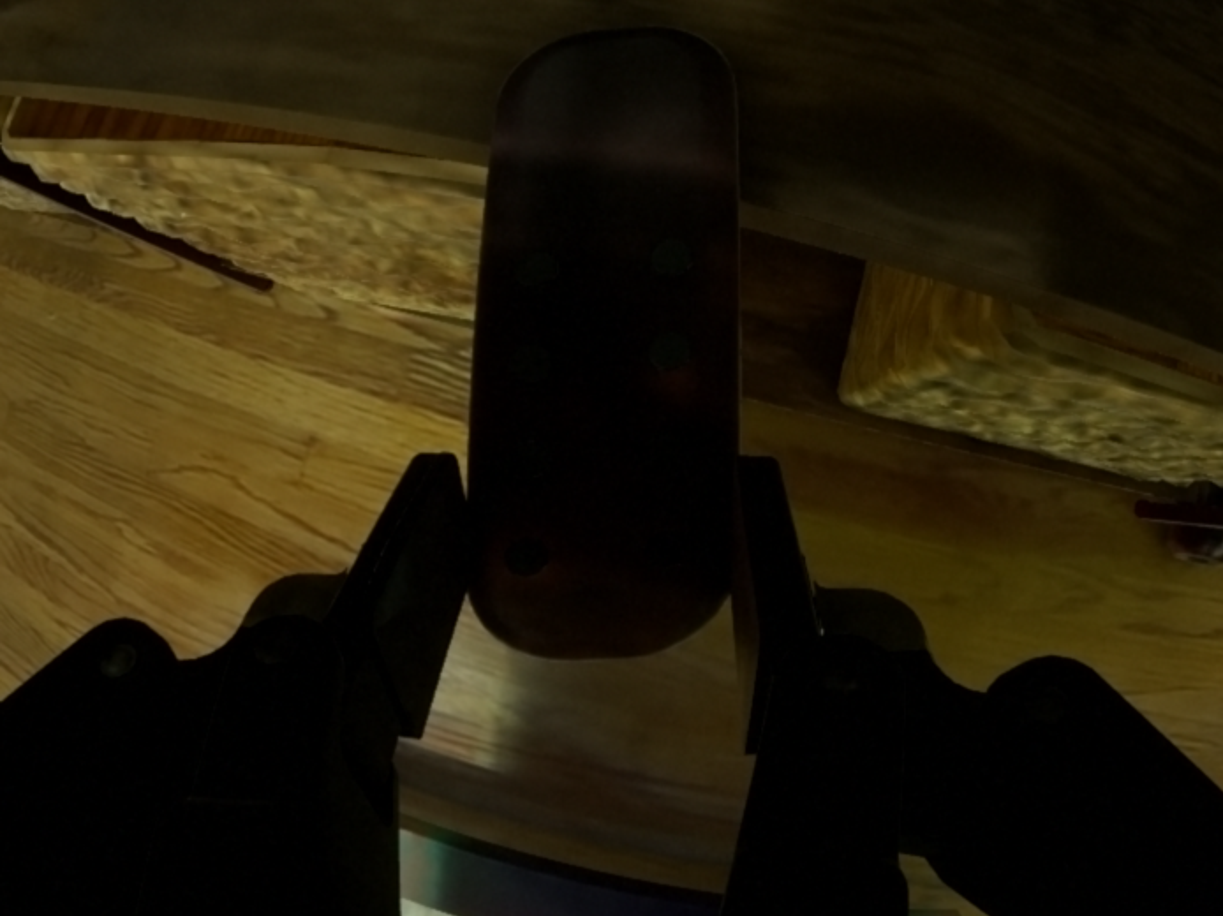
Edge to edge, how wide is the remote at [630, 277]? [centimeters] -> ~4.1cm
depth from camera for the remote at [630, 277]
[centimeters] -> ~10.7cm
